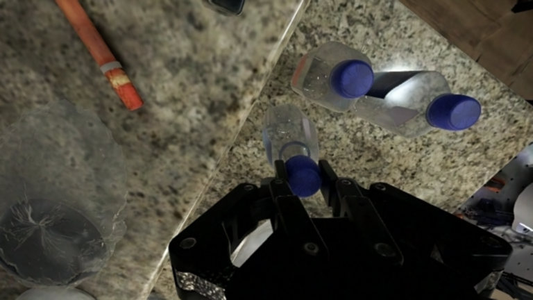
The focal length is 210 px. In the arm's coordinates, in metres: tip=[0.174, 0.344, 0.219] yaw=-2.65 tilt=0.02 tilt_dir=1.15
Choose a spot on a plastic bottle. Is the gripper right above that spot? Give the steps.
Plastic bottle: at (393, 100)
Spot straight below the gripper: (283, 122)
Offset right in the image ~ 0.104 m
Offset up in the image ~ 0.051 m
Image right, in the arm's axes = (cos(yaw), sin(yaw)) = (cos(-2.65), sin(-2.65)) = (-0.882, -0.472)
Image up, in the arm's axes = (-sin(yaw), cos(yaw)) = (0.472, -0.882)
Move = offset right * image right + offset up * image up = 0.104 * (-0.882, -0.472) + 0.051 * (0.472, -0.882) = (-0.068, -0.094) m
New position = tip + move = (0.174, 0.344) + (-0.068, -0.094) = (0.106, 0.250) m
Distance to move = sqrt((-0.068)**2 + (-0.094)**2) = 0.116 m
Lined up (within 0.02 m)? 0.116 >= 0.02, so no
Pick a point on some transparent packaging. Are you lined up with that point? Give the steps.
Transparent packaging: at (63, 145)
Spot straight below the gripper: (283, 122)
Offset right in the image ~ -0.243 m
Offset up in the image ~ 0.005 m (as if seen from straight overhead; perspective puts the point's pixel below the landing spot)
Image right, in the arm's axes = (cos(yaw), sin(yaw)) = (cos(-2.65), sin(-2.65)) = (-0.882, -0.472)
Image up, in the arm's axes = (-sin(yaw), cos(yaw)) = (0.472, -0.882)
Move = offset right * image right + offset up * image up = -0.243 * (-0.882, -0.472) + 0.005 * (0.472, -0.882) = (0.217, 0.110) m
New position = tip + move = (0.174, 0.344) + (0.217, 0.110) = (0.391, 0.454) m
Distance to move = sqrt(0.217**2 + 0.110**2) = 0.243 m
Lined up (within 0.02 m)? 0.243 >= 0.02, so no
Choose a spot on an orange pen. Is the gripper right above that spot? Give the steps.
Orange pen: at (69, 10)
Spot straight below the gripper: (283, 122)
Offset right in the image ~ -0.208 m
Offset up in the image ~ 0.131 m
Image right, in the arm's axes = (cos(yaw), sin(yaw)) = (cos(-2.65), sin(-2.65)) = (-0.882, -0.472)
Image up, in the arm's axes = (-sin(yaw), cos(yaw)) = (0.472, -0.882)
Move = offset right * image right + offset up * image up = -0.208 * (-0.882, -0.472) + 0.131 * (0.472, -0.882) = (0.245, -0.017) m
New position = tip + move = (0.174, 0.344) + (0.245, -0.017) = (0.419, 0.327) m
Distance to move = sqrt(0.245**2 + (-0.017)**2) = 0.246 m
Lined up (within 0.02 m)? 0.246 >= 0.02, so no
